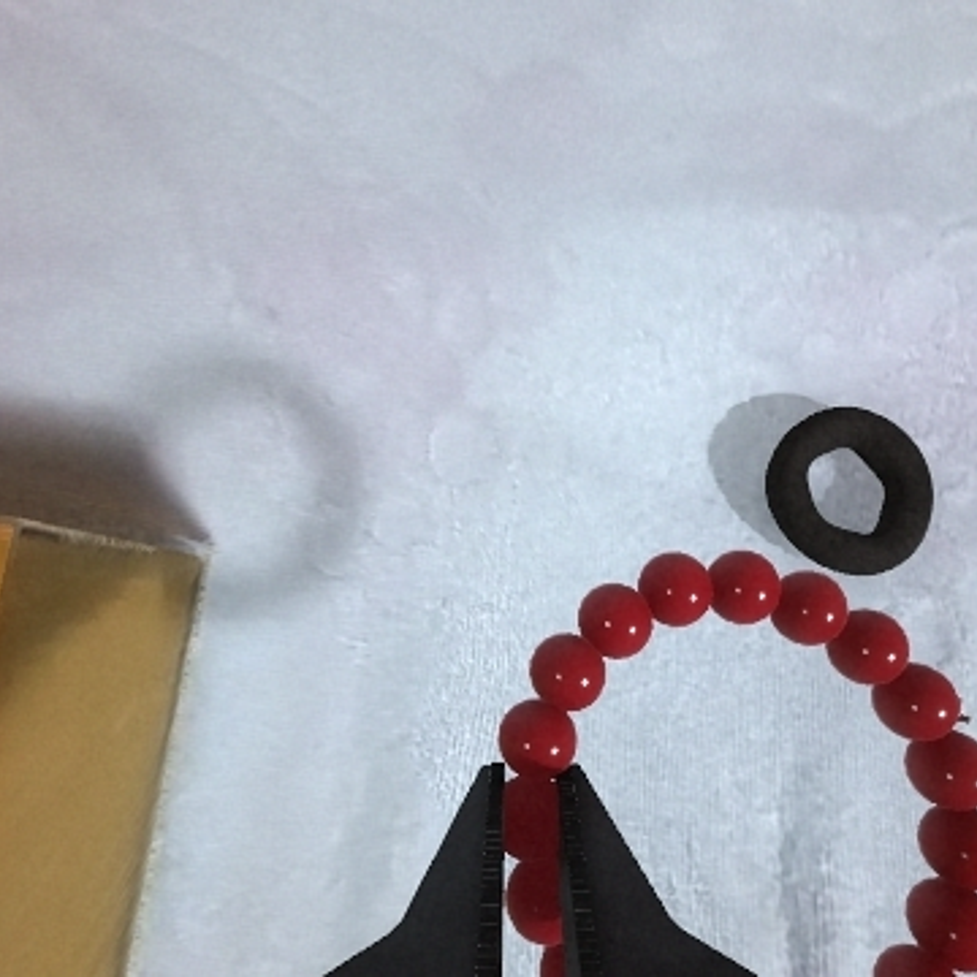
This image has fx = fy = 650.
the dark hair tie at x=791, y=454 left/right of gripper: Right.
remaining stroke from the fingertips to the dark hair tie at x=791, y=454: 10.3 cm.
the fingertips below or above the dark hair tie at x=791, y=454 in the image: Below.
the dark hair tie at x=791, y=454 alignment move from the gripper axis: 7.4 cm to the right / 2.0 cm up.
